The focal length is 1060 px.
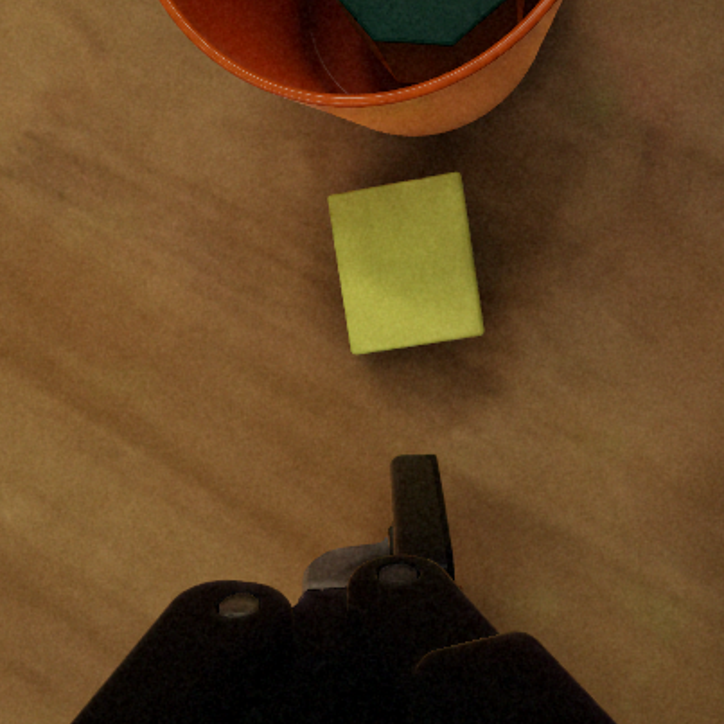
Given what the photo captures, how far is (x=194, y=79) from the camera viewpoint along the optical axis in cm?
25.8

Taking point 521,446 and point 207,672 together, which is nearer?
point 207,672

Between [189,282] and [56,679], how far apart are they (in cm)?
10.8

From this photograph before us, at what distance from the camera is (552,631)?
248mm

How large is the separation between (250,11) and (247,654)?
147 millimetres

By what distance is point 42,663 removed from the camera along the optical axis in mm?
270

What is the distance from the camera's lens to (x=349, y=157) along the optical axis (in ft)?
0.83

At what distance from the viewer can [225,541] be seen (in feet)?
0.86

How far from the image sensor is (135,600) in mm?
265

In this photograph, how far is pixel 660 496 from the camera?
9.58 inches

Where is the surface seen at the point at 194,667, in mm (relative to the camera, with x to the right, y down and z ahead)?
(-17, 31, 105)

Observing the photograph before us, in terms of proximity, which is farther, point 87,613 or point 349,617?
point 87,613

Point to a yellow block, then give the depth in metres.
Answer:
[392, 247], 0.222 metres

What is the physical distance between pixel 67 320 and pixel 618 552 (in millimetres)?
146

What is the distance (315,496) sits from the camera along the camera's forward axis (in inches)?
10.10

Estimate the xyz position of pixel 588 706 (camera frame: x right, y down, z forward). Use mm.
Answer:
(19, 30, 91)

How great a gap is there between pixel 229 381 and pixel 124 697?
0.529 feet

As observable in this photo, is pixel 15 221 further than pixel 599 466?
Yes
